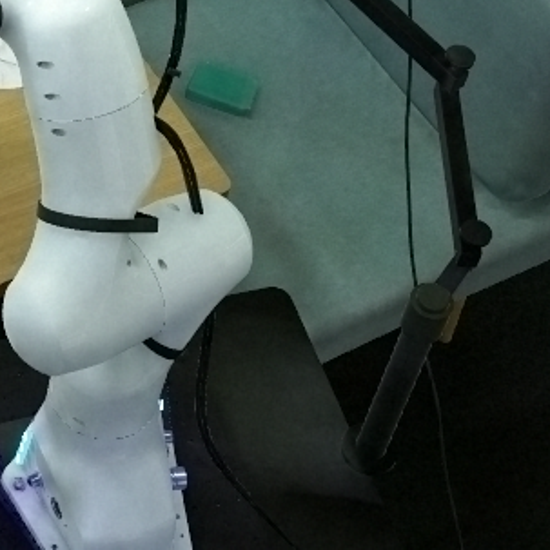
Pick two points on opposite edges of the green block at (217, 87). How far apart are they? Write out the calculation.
Physical size: about 9.2 cm
Edges: (190, 78), (252, 99)
Apparent size = sqrt((252 - 190)^2 + (99 - 78)^2) = 65 px
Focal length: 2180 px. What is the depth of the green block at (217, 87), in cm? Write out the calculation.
Depth = focal length * physical size / apparent size = 2180 * 9.2 / 65 = 308.6 cm
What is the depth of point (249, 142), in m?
3.056
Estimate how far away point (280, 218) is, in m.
2.979
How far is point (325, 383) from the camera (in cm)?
242.1
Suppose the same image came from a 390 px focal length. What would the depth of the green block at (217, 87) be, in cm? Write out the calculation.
Depth = focal length * physical size / apparent size = 390 * 9.2 / 65 = 55.2 cm
